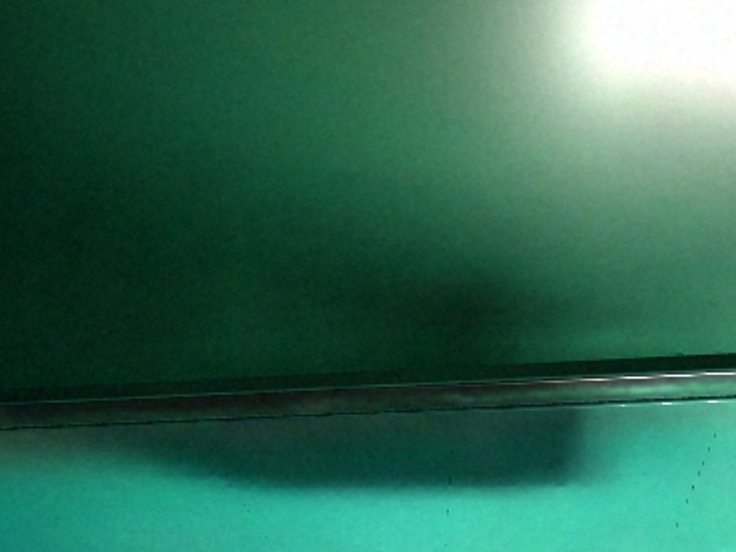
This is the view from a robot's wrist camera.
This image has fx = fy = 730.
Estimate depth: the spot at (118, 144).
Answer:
0.115 m
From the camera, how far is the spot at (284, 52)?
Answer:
0.103 m
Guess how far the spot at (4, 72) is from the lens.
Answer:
0.111 m
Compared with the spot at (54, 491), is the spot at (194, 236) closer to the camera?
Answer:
Yes
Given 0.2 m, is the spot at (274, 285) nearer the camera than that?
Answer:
Yes
